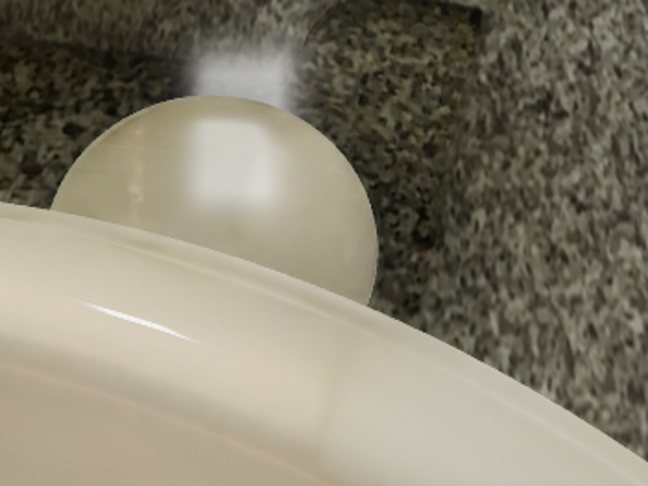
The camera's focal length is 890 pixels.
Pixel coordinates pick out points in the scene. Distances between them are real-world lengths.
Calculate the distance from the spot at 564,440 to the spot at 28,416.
approximately 0.059 meters
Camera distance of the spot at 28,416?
approximately 0.100 meters
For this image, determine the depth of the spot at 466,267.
approximately 0.242 meters
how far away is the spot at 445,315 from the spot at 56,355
approximately 0.164 meters
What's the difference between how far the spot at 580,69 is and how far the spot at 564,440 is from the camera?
approximately 0.175 meters
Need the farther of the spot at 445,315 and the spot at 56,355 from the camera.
the spot at 445,315
